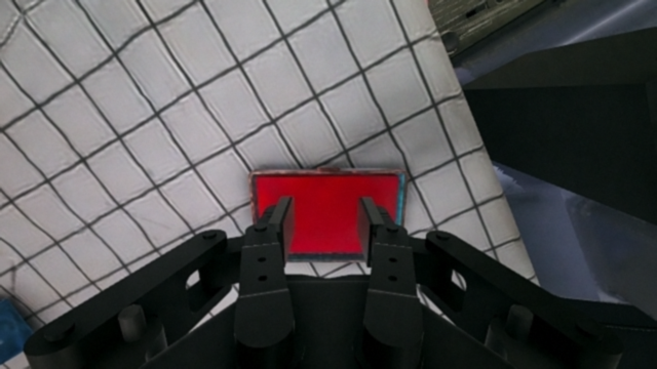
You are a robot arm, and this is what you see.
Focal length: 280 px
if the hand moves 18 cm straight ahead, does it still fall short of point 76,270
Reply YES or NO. NO.
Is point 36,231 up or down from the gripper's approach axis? Down.
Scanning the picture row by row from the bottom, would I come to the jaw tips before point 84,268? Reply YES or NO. NO.
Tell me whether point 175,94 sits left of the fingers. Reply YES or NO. YES.
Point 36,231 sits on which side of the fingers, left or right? Left.
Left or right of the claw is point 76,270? Left.
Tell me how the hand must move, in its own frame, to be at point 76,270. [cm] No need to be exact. 23 cm left, 9 cm down, 8 cm forward.
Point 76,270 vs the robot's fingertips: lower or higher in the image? Lower.
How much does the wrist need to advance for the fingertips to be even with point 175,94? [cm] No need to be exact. 8 cm.
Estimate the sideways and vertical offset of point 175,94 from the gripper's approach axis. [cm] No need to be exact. 11 cm left, 6 cm up.
